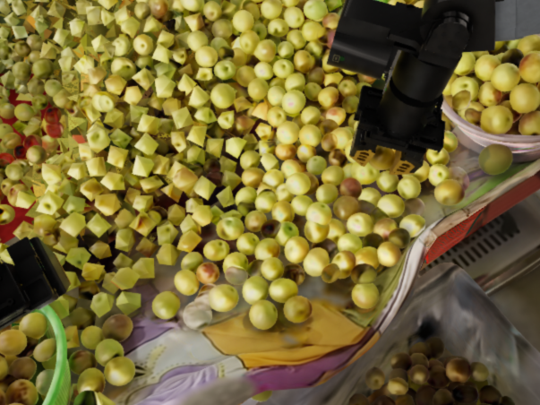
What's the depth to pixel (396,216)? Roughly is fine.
34 inches
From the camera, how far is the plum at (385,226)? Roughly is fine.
33 inches
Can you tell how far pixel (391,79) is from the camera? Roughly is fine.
24 inches
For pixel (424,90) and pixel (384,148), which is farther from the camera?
pixel (384,148)
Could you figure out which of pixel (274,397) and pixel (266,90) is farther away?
pixel (266,90)
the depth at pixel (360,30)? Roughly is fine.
22 inches
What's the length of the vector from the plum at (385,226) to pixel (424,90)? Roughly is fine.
12 inches
